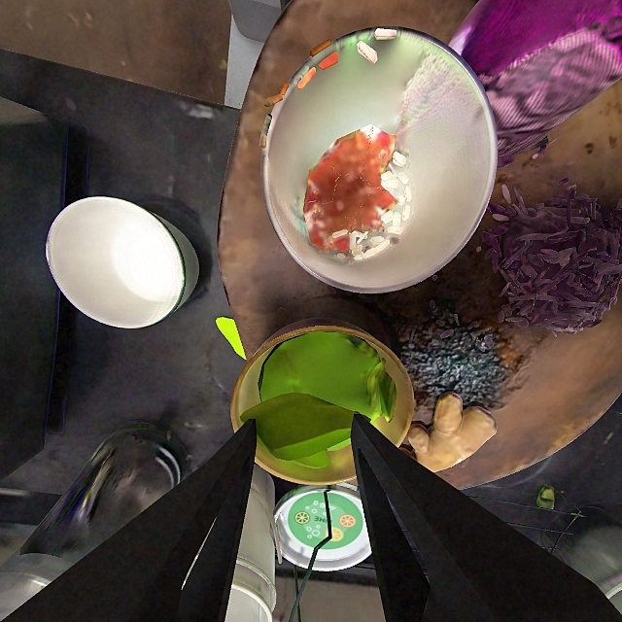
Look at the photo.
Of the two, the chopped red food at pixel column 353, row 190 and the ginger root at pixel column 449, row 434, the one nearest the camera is the chopped red food.
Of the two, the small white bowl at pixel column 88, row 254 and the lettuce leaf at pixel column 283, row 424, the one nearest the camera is the lettuce leaf.
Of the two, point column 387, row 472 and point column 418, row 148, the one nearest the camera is point column 387, row 472.
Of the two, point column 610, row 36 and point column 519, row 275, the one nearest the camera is point column 610, row 36.
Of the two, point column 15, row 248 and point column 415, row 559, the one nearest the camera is point column 415, row 559.
